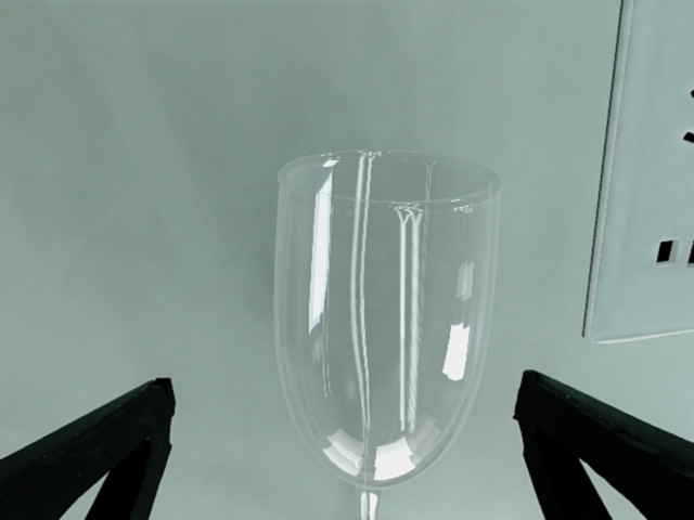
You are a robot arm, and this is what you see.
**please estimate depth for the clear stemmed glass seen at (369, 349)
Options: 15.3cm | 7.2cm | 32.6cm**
7.2cm

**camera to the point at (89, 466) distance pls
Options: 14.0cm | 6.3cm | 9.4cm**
6.3cm

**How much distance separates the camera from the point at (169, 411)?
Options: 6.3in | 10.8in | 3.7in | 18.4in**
3.7in

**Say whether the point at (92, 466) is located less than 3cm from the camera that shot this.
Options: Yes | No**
No

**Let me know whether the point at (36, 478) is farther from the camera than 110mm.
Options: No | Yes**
No

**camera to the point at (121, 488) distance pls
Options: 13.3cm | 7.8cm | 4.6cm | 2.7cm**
7.8cm

